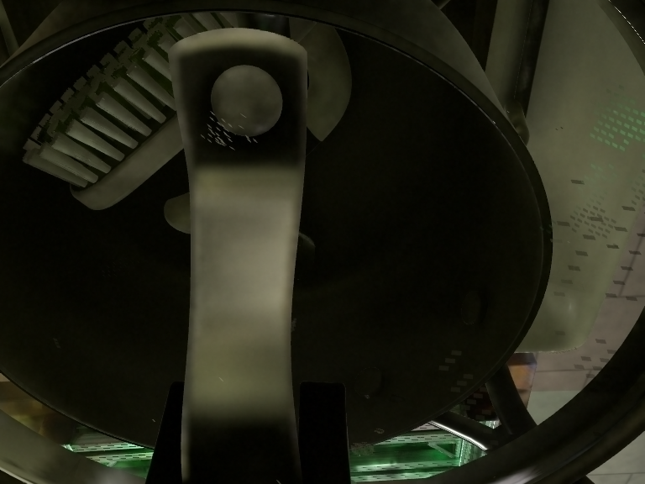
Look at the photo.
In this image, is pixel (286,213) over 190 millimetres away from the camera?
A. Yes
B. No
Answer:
B.
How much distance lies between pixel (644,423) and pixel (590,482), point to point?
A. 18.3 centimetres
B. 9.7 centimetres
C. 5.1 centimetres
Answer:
B.
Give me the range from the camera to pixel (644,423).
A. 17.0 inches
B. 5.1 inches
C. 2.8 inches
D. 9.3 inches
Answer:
B.
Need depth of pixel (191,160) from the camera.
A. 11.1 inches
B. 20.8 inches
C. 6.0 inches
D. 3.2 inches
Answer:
D.
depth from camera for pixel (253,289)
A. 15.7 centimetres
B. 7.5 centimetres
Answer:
B.
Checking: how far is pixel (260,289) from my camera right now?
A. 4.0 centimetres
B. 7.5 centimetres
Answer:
B.
